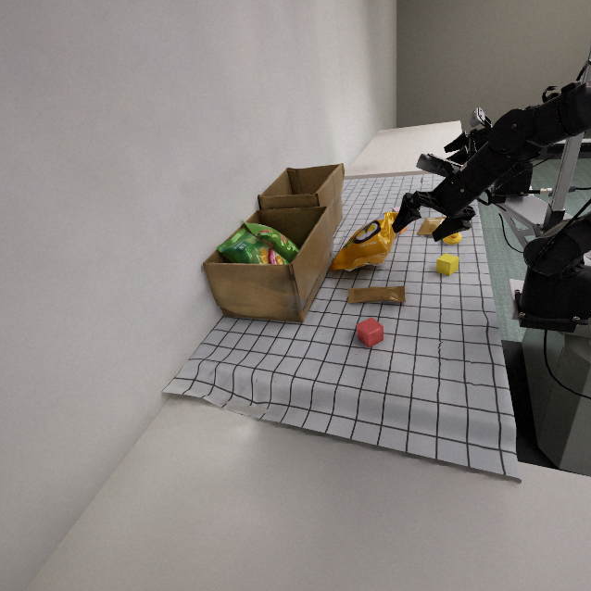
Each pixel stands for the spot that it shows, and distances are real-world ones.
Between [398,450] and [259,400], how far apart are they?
0.822 ft

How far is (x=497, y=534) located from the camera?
37.3cm

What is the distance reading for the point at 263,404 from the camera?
58.6 cm

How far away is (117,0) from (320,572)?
2.688ft

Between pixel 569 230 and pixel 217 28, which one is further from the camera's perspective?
pixel 217 28

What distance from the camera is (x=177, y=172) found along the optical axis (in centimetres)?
62.2

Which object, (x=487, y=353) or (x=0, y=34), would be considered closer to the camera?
(x=0, y=34)

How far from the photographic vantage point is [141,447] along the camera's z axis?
54.7 cm

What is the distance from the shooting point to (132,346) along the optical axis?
54.3 centimetres

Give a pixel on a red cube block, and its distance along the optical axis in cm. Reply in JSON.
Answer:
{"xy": [367, 330], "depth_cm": 60.4}

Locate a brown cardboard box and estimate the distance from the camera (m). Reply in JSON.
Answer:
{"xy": [235, 291], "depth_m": 0.712}

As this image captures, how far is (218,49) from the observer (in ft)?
2.372

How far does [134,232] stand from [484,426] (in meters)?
0.607

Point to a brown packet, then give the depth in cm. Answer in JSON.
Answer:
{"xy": [369, 293], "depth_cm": 72.7}

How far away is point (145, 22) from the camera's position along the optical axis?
53.7 cm

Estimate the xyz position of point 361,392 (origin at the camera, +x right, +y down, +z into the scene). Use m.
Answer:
(0.109, 0.159, 0.535)

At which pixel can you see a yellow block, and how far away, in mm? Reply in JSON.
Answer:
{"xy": [445, 263], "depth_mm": 753}

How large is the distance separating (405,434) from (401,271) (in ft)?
1.422

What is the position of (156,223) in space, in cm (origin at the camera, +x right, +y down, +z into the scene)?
(-24.7, -12.8, 57.8)

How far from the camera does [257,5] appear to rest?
874 millimetres

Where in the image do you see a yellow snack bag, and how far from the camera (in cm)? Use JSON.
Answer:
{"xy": [357, 250], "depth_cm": 78.5}
